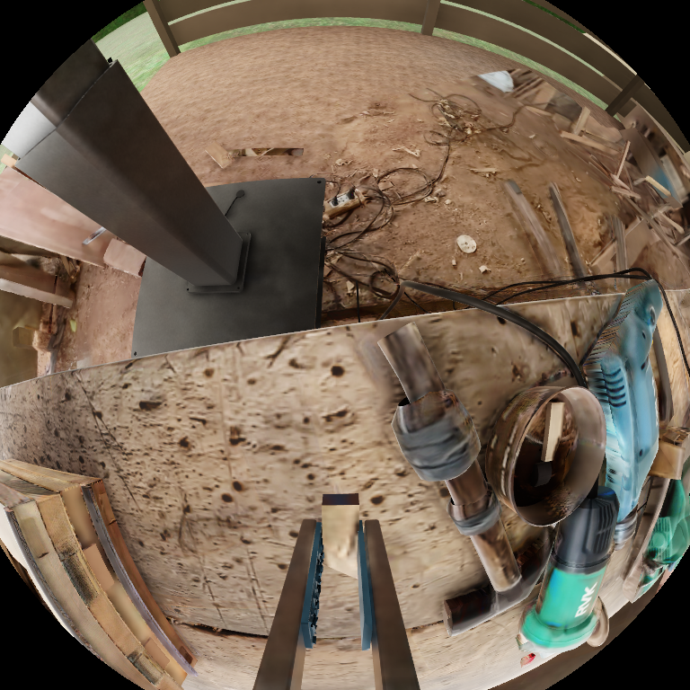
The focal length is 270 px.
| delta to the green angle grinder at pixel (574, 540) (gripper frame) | right by 0.200 meters; down by 0.087 meters; forward by 0.036 meters |
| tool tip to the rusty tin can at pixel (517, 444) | 0.125 meters |
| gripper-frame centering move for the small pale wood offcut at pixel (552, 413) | right by 0.169 meters; up by 0.026 meters |
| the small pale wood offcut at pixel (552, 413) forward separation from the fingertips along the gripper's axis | 0.076 meters |
